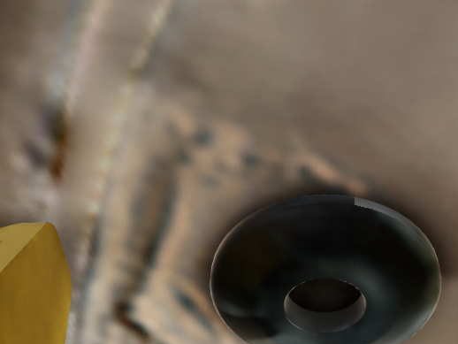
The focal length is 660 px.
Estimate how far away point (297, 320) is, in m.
0.104
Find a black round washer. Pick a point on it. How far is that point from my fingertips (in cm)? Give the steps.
Where the fingertips would meet: at (274, 260), depth: about 10.0 cm
Black round washer: at (344, 223), depth: about 9.1 cm
Ahead = object depth - fingertip depth = 9.1 - 10.0 = -0.9 cm
Right of the fingertips: about 1.0 cm
Down from the fingertips: about -0.6 cm
Distance = sqrt(ahead^2 + right^2 + down^2) = sqrt((-0.9)^2 + 1.0^2 + (-0.6)^2) = 1.5 cm
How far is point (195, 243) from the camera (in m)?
0.101
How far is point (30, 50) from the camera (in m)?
0.081
